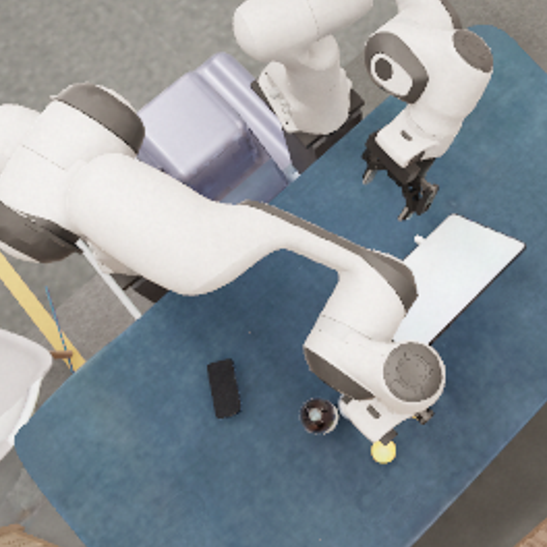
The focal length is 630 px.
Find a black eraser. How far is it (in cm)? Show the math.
Location: (222, 380)
Edges: (219, 360), (230, 416)
Span in pixels = √((230 - 219)² + (416 - 360)²) = 57 px
Physical span ≈ 11.3 cm
Depth = focal length · physical span / span in pixels = 630 · 11.3 / 57 = 124.9 cm
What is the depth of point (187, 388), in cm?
128.4
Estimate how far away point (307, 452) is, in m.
1.251
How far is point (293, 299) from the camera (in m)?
1.325
